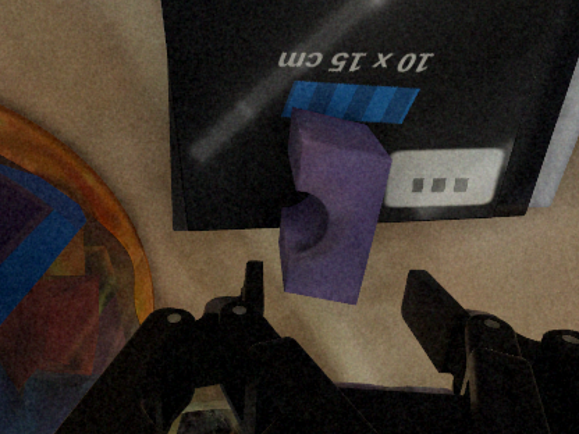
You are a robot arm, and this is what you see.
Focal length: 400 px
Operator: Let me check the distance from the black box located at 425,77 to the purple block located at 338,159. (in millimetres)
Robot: 64 mm.
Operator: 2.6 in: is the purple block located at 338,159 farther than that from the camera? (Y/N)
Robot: Y.
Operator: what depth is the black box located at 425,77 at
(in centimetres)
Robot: 18.0 cm.
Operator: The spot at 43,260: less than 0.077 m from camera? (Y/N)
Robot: N.
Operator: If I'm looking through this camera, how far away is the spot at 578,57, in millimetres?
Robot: 203 mm.
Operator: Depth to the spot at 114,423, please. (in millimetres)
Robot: 72 mm.
